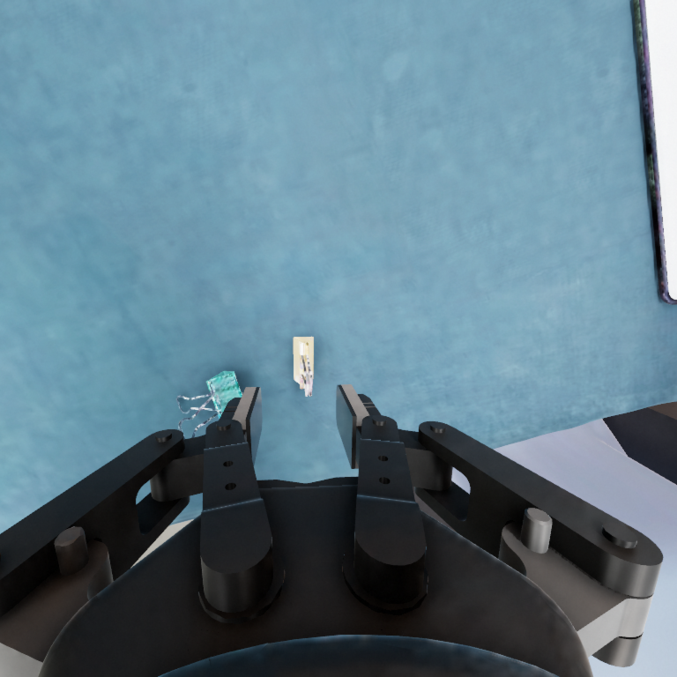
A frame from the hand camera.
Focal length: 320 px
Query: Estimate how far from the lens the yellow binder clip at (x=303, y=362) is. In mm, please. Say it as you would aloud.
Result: Two hundred four millimetres
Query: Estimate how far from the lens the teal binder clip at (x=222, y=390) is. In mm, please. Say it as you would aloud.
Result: Two hundred twenty-three millimetres
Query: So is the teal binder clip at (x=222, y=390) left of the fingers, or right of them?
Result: Left
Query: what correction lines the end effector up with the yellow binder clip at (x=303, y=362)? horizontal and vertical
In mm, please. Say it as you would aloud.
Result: Right four millimetres, up seven millimetres
